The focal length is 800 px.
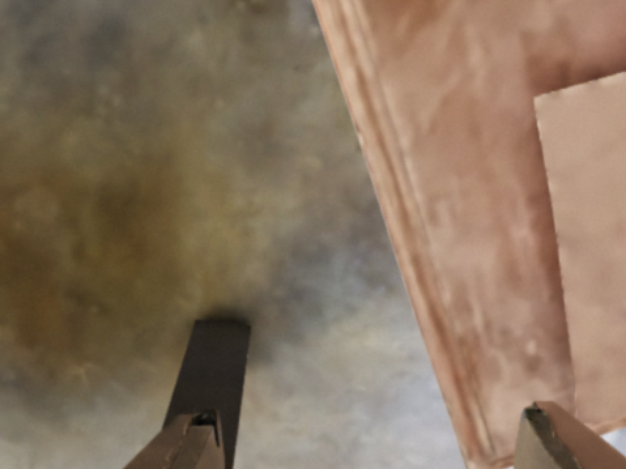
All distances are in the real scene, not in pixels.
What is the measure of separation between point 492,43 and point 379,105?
0.125ft

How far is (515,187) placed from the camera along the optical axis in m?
0.25

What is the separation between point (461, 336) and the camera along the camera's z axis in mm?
263

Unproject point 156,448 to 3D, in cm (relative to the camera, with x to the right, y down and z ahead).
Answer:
(-1.7, 2.3, 8.6)

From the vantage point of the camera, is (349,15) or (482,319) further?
(482,319)

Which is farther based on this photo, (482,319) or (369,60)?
(482,319)

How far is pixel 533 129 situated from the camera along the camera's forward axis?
245 millimetres

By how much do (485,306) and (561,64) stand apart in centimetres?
8.0

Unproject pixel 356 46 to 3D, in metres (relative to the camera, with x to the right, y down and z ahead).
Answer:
(0.013, -0.057, 0.239)

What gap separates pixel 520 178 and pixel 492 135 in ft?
0.06

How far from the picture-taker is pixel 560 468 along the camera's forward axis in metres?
0.07

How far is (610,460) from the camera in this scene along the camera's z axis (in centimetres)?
7.7

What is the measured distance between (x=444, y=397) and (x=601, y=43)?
0.13m

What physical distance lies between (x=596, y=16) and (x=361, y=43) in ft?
0.23

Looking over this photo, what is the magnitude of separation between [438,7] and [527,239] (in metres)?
0.08

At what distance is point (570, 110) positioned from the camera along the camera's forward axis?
0.23 meters

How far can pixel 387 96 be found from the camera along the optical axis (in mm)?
241

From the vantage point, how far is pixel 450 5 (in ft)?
0.77

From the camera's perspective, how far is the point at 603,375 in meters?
0.26

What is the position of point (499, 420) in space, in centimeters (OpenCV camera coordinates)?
(6.4, 6.3, 27.2)
